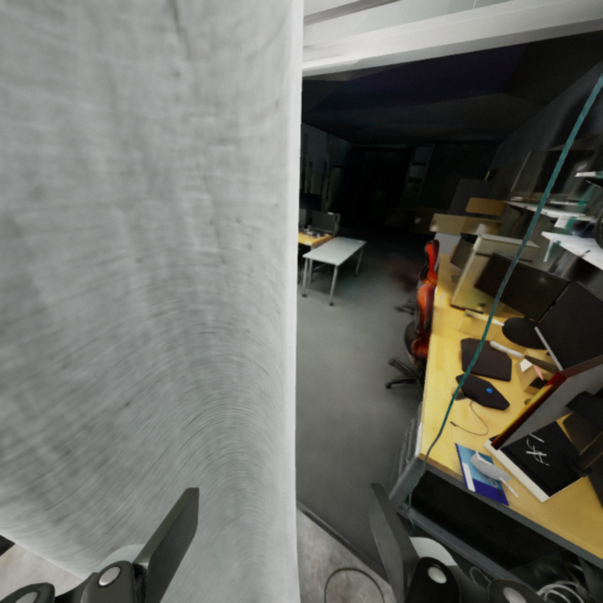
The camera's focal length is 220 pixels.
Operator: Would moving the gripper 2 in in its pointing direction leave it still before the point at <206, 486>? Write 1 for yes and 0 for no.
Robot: 1
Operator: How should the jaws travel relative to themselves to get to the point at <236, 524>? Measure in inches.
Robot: Left by 2.9 in; down by 6.2 in; forward by 6.6 in.
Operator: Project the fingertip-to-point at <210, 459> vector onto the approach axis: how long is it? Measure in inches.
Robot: Roughly 3.0 in.
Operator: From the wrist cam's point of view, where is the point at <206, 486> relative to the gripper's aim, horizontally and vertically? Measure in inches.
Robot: Left by 3.1 in; down by 2.4 in.
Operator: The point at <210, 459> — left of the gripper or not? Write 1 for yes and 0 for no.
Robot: 1
